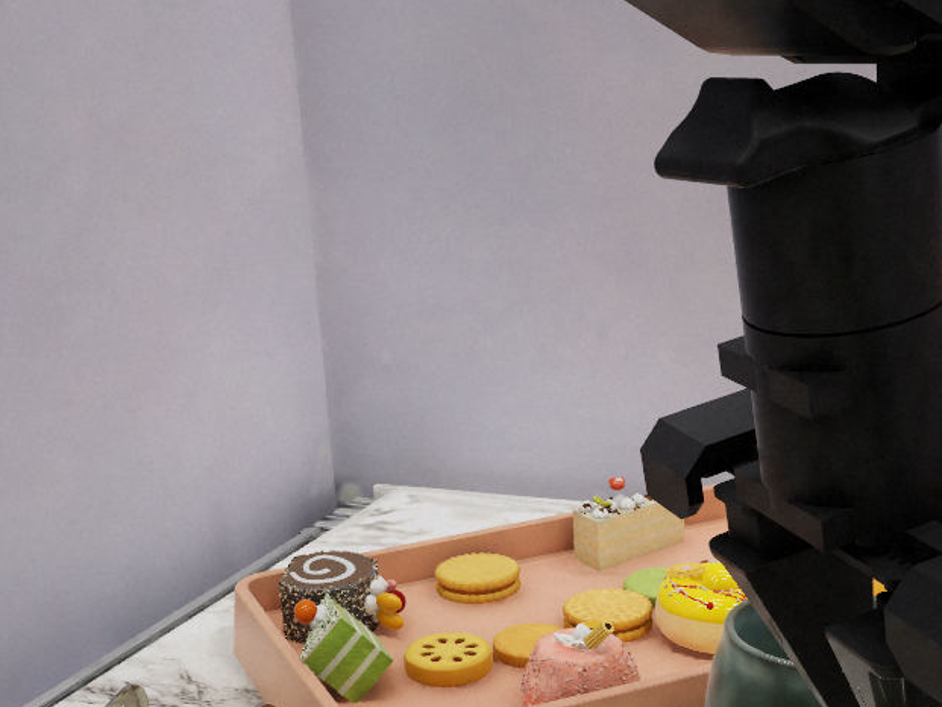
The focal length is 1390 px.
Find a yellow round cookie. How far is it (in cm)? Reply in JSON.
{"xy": [477, 653], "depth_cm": 70.2}
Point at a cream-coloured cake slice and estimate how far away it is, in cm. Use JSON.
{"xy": [601, 527], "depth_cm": 81.3}
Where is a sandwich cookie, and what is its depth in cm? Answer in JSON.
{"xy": [475, 574], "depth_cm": 79.2}
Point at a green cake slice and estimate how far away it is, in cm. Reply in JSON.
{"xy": [335, 642], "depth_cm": 67.4}
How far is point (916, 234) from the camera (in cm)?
36.0
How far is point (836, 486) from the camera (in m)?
0.390
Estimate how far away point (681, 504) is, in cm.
47.2
